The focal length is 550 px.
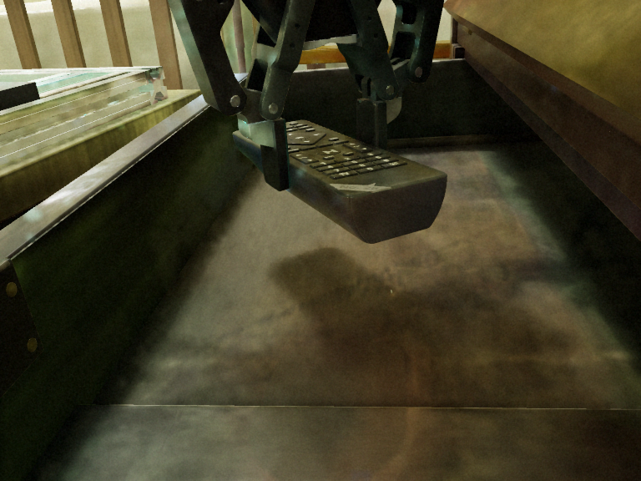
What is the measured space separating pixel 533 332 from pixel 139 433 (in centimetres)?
19.2

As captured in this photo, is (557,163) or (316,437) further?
(557,163)

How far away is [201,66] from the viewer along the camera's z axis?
249mm

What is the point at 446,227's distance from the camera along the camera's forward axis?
400 mm

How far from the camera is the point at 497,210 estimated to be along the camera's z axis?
420mm

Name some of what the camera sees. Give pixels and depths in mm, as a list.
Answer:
- remote control (361, 200): 235 mm
- long thin rod (235, 11): 1022 mm

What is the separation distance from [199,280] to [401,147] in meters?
0.306

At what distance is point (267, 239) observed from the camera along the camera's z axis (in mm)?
408

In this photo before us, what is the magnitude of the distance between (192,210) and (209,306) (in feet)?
0.316

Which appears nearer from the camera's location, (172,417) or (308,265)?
(172,417)

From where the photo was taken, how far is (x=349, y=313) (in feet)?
1.016

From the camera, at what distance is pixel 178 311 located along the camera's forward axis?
327mm

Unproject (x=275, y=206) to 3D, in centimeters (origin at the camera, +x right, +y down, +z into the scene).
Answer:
(-3.8, -2.8, 46.6)

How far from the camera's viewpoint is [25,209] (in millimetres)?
435

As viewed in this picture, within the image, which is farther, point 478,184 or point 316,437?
point 478,184

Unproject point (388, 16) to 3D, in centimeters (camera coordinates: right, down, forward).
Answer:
(13.1, -43.2, 106.7)

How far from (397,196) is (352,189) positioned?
0.067 ft

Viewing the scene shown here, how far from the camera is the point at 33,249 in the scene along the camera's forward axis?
0.221m
